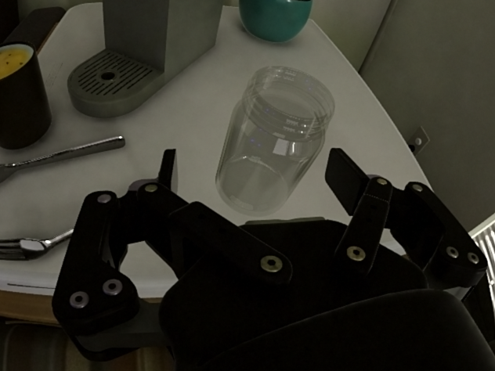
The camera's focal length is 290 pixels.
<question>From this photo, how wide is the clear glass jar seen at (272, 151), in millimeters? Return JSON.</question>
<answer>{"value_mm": 73}</answer>
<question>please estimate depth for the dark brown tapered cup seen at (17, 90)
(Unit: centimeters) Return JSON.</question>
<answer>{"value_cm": 23.3}</answer>
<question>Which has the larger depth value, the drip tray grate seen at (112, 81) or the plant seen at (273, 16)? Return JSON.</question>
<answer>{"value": "plant"}</answer>
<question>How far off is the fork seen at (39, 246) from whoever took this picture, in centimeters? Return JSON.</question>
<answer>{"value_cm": 21.1}</answer>
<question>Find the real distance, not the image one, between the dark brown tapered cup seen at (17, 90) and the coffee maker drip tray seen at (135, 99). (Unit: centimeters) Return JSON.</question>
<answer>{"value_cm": 14.0}</answer>
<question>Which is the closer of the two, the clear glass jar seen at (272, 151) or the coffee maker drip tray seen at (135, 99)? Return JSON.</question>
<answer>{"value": "clear glass jar"}</answer>
